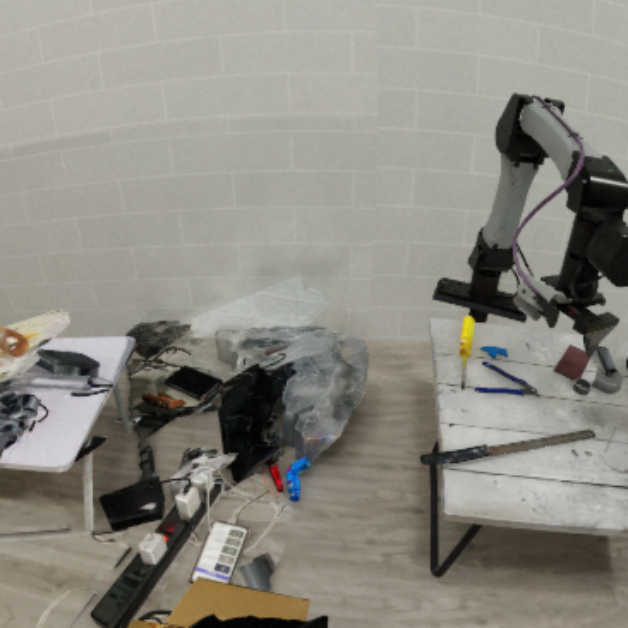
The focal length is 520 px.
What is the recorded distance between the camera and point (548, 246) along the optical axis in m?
1.349

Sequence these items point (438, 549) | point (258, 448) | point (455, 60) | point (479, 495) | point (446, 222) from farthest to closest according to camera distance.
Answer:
point (446, 222) > point (455, 60) > point (258, 448) > point (438, 549) > point (479, 495)

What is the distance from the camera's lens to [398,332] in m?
1.504

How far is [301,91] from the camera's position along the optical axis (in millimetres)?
1156

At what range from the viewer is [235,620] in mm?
633

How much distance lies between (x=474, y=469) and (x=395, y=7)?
0.982 metres

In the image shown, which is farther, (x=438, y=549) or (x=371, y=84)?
(x=371, y=84)

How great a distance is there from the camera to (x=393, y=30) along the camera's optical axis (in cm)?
107.6

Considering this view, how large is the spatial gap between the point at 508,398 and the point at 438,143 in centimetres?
68.1

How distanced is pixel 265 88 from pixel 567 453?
3.239ft

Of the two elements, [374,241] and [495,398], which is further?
[374,241]

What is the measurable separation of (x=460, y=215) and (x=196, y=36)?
0.783 meters

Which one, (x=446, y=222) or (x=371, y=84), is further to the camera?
(x=446, y=222)

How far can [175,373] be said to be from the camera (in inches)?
51.29

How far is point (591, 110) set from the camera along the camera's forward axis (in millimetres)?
1147

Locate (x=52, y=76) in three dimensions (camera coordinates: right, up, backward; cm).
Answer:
(-62.4, 62.7, -109.8)

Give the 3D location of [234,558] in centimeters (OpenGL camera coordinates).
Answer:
(-13.9, -45.1, -87.2)

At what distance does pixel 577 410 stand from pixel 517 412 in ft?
0.391

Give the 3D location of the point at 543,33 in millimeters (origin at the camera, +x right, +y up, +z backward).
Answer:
(571, 684, -1057)

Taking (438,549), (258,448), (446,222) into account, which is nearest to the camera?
(438,549)

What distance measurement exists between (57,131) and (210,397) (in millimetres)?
805

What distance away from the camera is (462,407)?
2.630ft

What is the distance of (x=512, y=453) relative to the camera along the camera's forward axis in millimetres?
716
